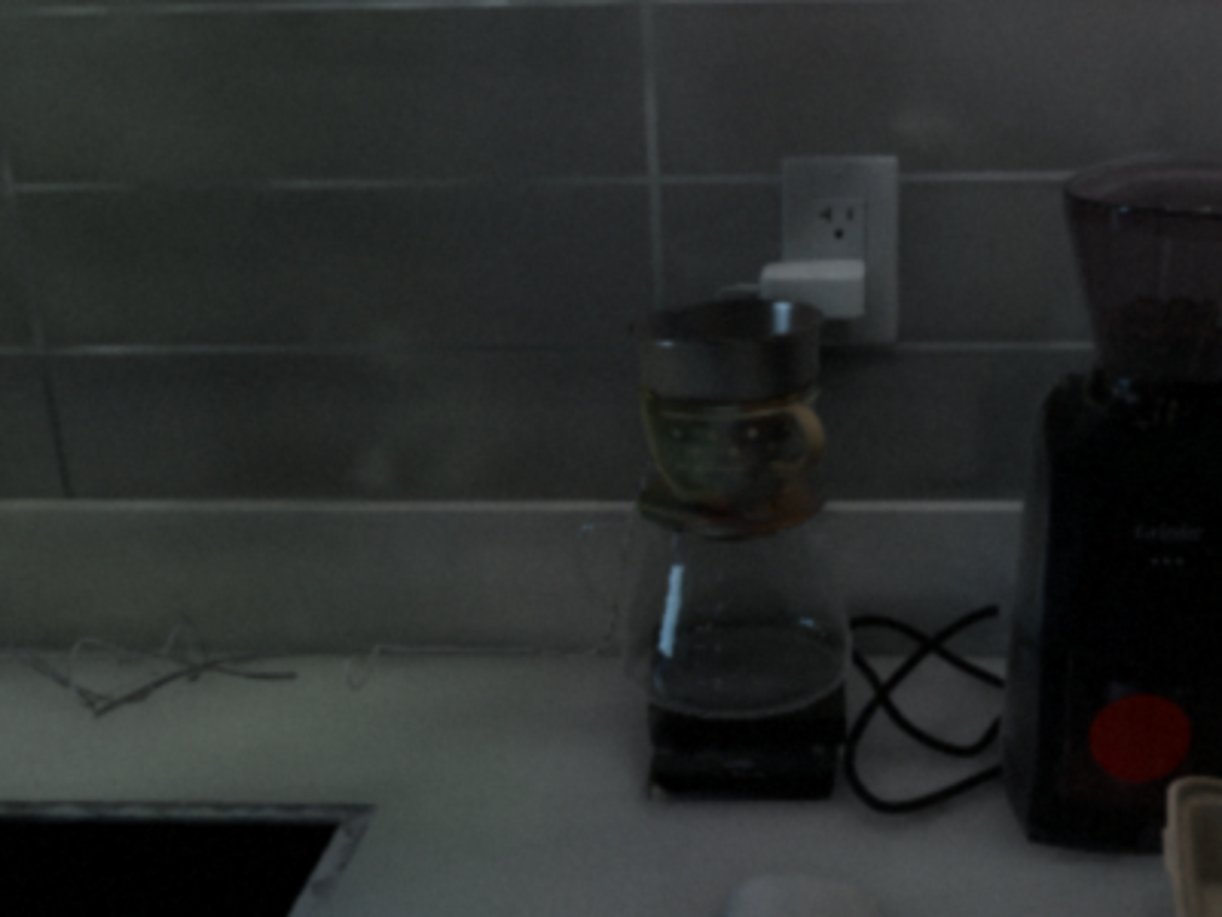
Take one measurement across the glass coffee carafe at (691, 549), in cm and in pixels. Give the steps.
Real size ≈ 15.6 cm
Opposite edges: (571, 562), (821, 537)
Size in pixels = sqrt((821 - 571)^2 + (562 - 537)^2) = 251 px
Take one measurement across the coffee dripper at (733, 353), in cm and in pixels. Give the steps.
Real size ≈ 9.8 cm
Opposite edges: (639, 353), (817, 353)
Size in pixels = 817 - 639 = 178 px
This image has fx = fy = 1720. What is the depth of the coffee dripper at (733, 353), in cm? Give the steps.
Depth = focal length * real size / size in pixels = 1720 * 9.8 / 178 = 94.7 cm
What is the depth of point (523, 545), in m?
1.122
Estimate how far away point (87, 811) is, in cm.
97.3
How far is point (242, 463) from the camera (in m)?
1.129
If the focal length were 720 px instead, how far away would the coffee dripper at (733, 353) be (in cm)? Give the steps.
Depth = focal length * real size / size in pixels = 720 * 9.8 / 178 = 39.6 cm
